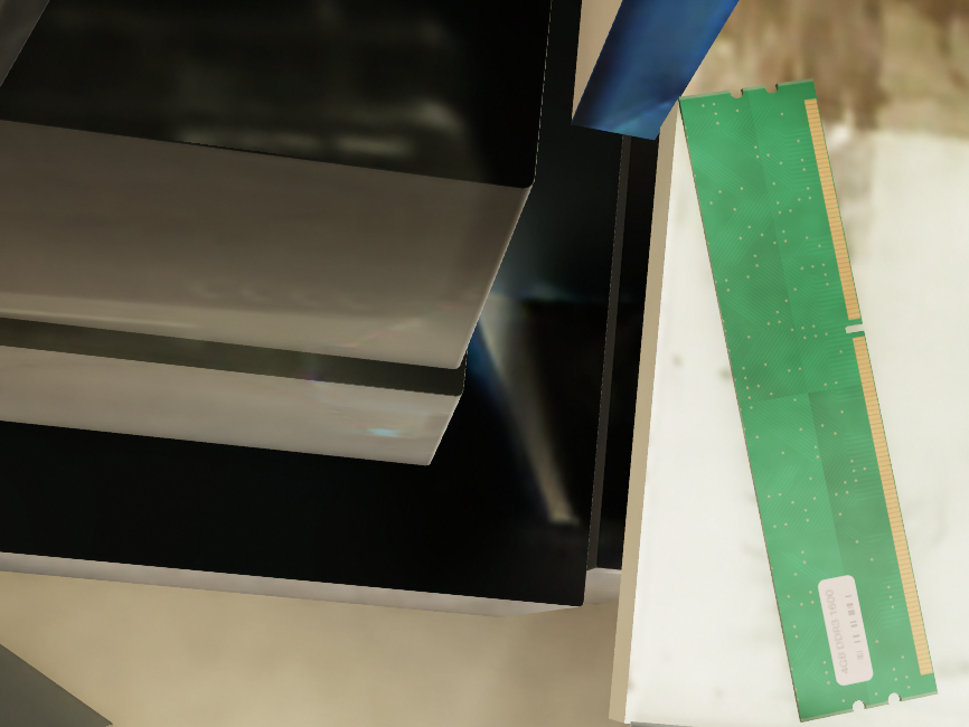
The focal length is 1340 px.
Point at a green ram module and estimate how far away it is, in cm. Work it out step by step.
Location: (777, 358)
Edge pixels: (744, 87), (869, 709)
Span in pixels = √((869 − 744)² + (709 − 87)²) = 634 px
Actual span ≈ 13.3 cm
Distance from the camera = focal length × actual span / span in pixels = 1340 × 13.3 / 634 = 28.1 cm
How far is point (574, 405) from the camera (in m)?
0.659
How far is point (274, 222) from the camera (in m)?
0.317
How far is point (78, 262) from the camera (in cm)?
36.8
